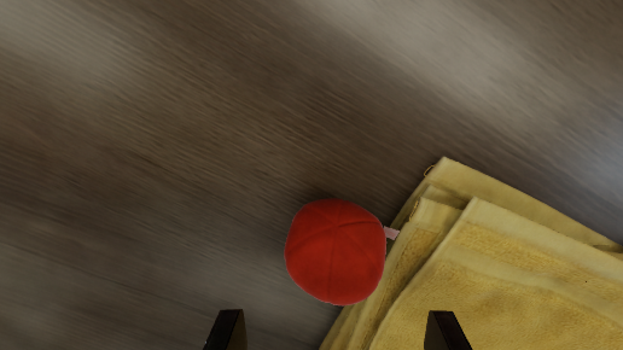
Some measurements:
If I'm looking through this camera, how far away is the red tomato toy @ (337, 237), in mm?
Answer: Roughly 117mm from the viewpoint.
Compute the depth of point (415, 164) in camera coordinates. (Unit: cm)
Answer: Maybe 15.0cm.
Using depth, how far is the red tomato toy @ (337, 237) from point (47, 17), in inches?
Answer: Roughly 6.6in in a straight line.
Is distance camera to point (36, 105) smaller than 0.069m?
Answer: No
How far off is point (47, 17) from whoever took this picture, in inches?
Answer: Around 5.2in.
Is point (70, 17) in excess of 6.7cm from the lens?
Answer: Yes
